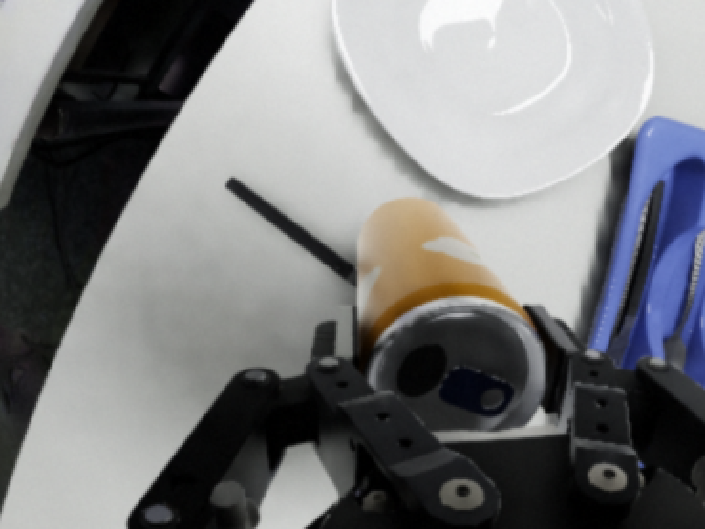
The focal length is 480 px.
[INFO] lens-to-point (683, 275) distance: 353 mm
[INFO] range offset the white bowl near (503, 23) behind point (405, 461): 222 mm
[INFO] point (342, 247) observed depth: 359 mm
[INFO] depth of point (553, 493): 74 mm
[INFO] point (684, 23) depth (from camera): 292 mm
